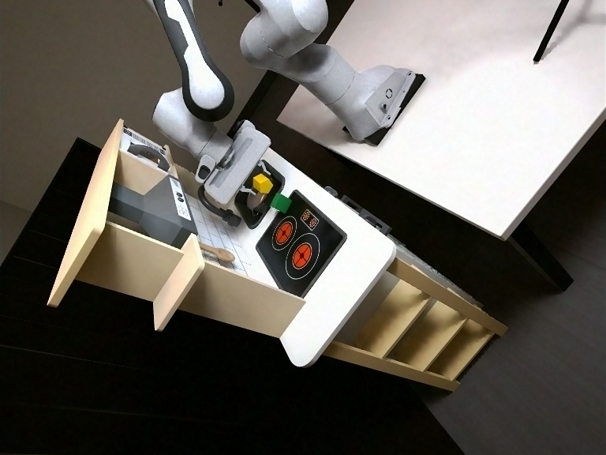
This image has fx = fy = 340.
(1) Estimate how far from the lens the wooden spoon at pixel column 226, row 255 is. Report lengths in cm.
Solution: 77.5cm
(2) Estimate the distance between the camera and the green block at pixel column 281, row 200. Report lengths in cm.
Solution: 84.8cm
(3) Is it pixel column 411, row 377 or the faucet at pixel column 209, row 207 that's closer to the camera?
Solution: pixel column 411, row 377
